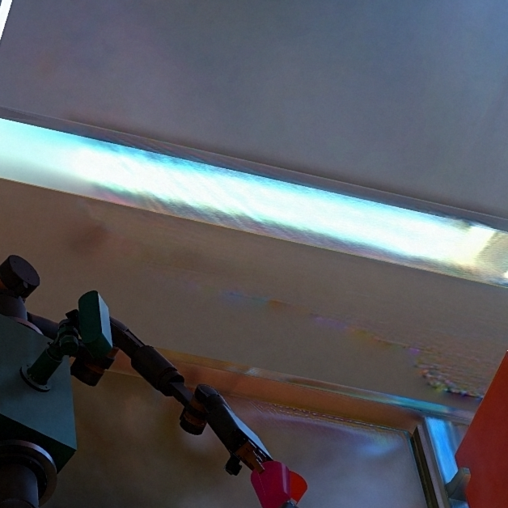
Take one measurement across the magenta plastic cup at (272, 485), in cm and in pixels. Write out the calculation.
Actual size ≈ 7.3 cm
Opposite edges: (256, 493), (290, 478)
Apparent size = √((290 - 256)² + (493 - 478)²) = 37 px
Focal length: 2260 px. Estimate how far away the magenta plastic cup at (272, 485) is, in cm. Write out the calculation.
Depth = focal length · actual size / apparent size = 2260 · 7.3 / 37 = 445.9 cm
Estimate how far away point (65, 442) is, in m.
4.123
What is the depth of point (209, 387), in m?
4.642
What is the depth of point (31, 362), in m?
4.254
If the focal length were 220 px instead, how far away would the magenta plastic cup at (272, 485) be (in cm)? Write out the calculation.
Depth = focal length · actual size / apparent size = 220 · 7.3 / 37 = 43.4 cm
